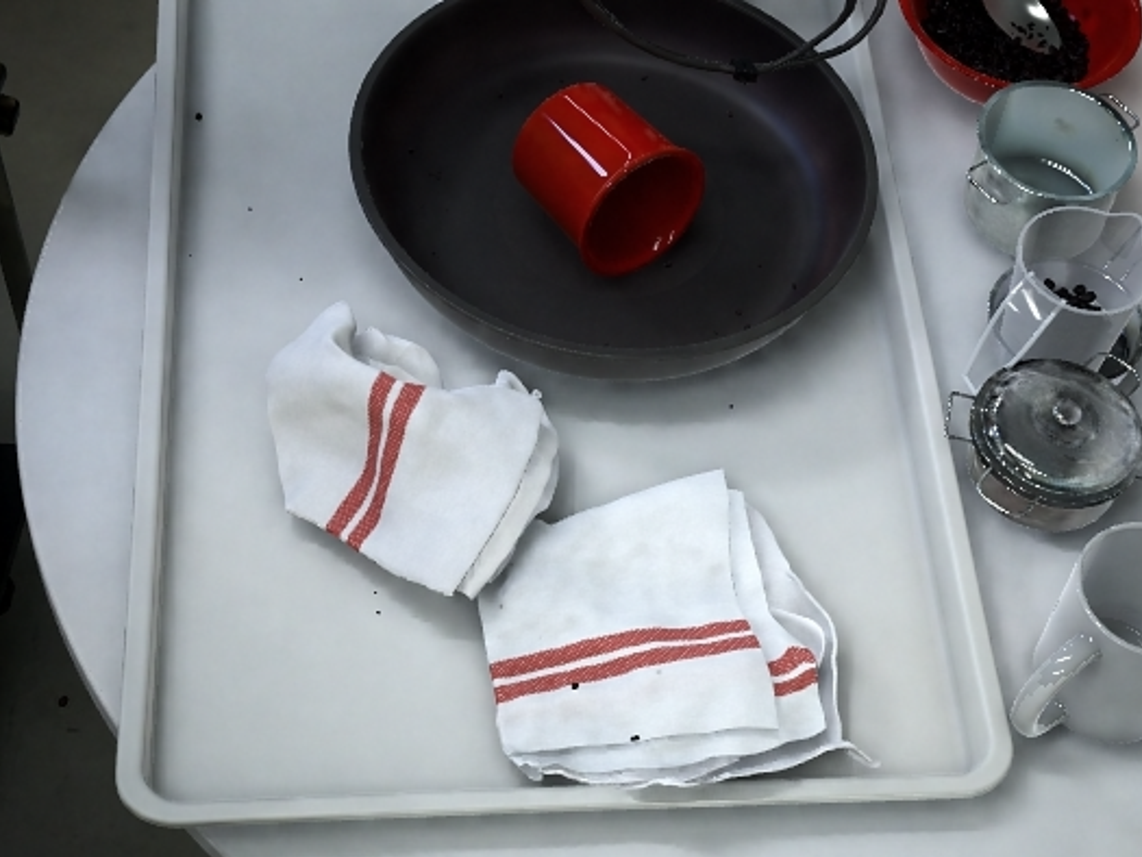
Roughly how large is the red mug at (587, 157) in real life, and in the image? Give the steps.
True size ≈ 11.4 cm
Edges: (537, 107), (673, 243)
Size in the image = sqrt((673 - 537)^2 + (243 - 107)^2) = 192 px
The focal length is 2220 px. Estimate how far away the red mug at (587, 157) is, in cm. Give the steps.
Distance from the camera = focal length * true size / size in the image = 2220 * 11.4 / 192 = 131.8 cm
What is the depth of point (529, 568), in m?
1.17
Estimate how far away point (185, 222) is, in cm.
130.1
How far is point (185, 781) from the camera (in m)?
1.10
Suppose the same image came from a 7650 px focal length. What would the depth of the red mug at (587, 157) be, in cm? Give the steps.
Distance from the camera = focal length * true size / size in the image = 7650 * 11.4 / 192 = 454.2 cm
